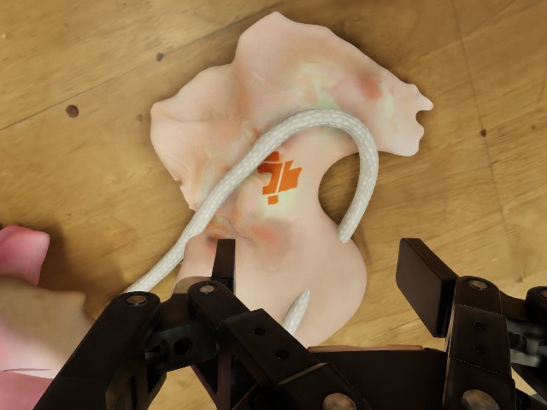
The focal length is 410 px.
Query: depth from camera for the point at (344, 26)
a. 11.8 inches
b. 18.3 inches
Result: a
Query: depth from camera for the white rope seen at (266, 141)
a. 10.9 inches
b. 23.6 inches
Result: a
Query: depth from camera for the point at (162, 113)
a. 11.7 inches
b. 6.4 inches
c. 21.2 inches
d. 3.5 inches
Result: a
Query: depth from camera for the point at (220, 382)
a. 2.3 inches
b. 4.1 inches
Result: b
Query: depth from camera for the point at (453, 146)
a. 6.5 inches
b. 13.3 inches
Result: b
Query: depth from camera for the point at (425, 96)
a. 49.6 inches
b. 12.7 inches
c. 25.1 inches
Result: b
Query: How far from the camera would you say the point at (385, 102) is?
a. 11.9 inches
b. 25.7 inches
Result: a
